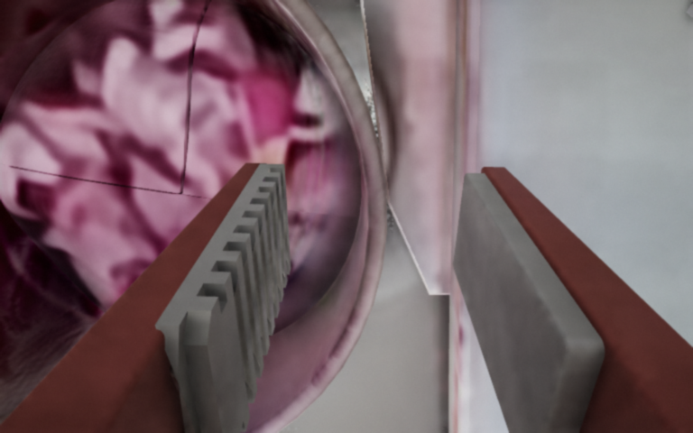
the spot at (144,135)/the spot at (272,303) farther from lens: spot at (144,135)
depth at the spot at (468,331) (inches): 6.2
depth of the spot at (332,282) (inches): 5.9
